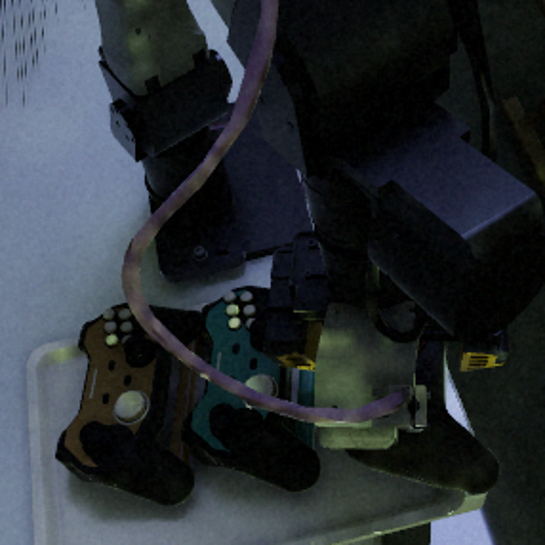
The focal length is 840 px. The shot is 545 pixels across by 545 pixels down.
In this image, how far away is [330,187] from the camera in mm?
385

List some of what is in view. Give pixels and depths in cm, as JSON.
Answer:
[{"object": "copper black game controller", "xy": [126, 385], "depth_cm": 57.4}]

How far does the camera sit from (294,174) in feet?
2.379

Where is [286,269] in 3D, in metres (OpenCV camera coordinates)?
(0.009, -0.001, 0.512)

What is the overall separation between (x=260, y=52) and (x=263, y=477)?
0.310 metres

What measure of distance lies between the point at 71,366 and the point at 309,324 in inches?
8.88

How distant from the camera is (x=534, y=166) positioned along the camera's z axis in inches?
51.32

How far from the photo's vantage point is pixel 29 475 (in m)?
0.597

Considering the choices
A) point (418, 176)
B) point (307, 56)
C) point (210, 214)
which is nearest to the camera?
point (307, 56)

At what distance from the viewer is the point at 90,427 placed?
21.45 inches

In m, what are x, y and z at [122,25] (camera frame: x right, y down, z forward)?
(-0.096, -0.158, 0.551)

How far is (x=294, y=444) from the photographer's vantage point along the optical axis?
0.546 meters

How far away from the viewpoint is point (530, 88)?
143.7 cm

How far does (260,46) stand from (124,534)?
0.368m

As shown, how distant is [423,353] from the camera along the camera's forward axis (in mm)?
549

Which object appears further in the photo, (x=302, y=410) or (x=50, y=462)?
(x=50, y=462)

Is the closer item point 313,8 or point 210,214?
point 313,8

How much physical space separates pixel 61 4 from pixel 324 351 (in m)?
0.653
